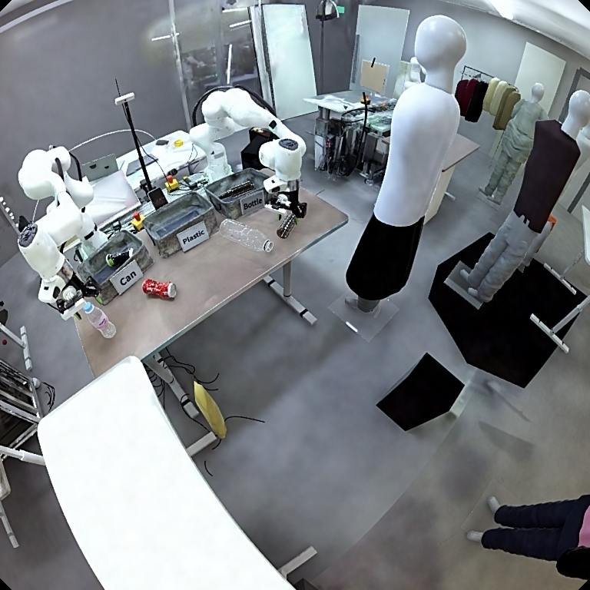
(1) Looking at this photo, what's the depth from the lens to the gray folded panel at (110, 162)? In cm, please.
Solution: 157.1 cm
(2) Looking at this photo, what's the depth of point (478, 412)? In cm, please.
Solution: 148.6 cm
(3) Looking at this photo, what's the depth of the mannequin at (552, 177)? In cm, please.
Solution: 103.5 cm
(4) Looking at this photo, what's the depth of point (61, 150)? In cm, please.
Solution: 66.3 cm
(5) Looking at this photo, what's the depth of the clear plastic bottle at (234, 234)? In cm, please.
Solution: 104.8 cm
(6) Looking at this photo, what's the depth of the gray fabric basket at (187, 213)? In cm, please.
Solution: 121.4 cm
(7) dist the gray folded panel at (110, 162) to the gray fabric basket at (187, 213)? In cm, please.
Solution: 106.7 cm
